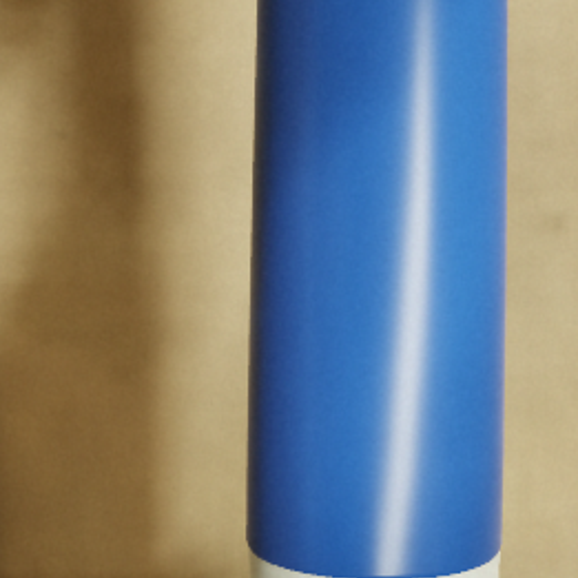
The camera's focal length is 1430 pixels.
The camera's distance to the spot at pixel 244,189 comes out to 13.5 cm.
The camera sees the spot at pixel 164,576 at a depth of 14.0 cm.
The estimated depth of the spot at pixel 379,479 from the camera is 7.7 cm.
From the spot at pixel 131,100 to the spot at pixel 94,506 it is 4.0 cm.
